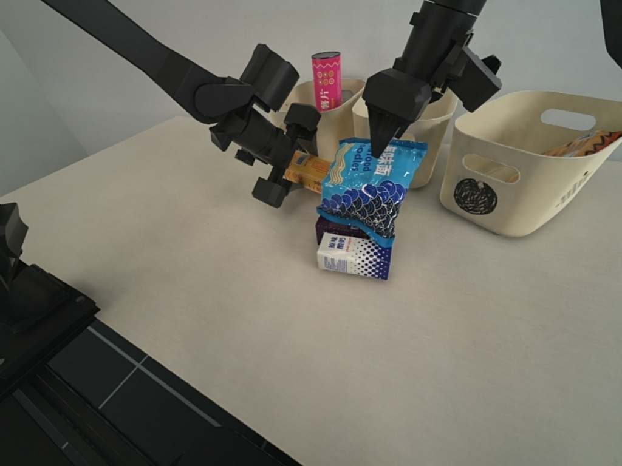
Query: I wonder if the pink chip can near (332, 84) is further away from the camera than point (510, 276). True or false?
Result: true
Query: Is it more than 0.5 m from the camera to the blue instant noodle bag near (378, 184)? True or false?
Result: false
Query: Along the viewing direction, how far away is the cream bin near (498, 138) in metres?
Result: 0.523 m
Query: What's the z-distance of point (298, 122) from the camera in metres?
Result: 0.441 m
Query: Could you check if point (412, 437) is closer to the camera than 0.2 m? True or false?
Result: false
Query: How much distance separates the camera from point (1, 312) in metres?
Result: 0.319 m
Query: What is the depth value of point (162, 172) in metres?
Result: 0.711 m
